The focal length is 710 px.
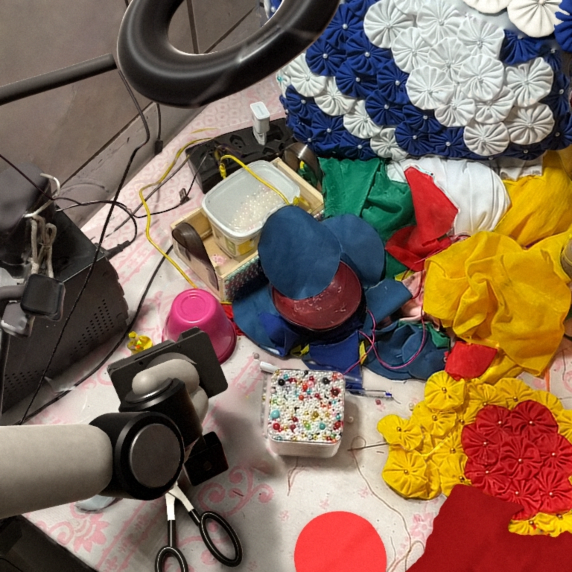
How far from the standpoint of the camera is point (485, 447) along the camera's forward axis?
0.835 m

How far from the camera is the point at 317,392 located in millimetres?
831

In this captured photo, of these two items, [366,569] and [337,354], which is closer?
[366,569]

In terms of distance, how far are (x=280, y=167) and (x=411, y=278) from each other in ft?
0.834

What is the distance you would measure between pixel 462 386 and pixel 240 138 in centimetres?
49.5

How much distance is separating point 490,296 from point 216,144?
0.466 m

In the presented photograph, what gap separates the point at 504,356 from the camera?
0.896 m

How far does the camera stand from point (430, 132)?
917 mm

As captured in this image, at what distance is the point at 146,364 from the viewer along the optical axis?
68.6cm

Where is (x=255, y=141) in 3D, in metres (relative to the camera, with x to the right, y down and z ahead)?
(-0.047, -0.220, 1.076)

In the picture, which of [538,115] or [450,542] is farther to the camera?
[538,115]

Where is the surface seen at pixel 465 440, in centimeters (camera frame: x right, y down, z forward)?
(21.4, 18.4, 84.5)

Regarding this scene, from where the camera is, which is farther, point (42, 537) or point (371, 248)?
point (371, 248)

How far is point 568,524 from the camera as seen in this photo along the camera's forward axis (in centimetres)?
79.2

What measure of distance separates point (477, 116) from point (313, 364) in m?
0.366

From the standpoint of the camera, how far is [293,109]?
1.007 meters

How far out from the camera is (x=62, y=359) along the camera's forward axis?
87.8 cm
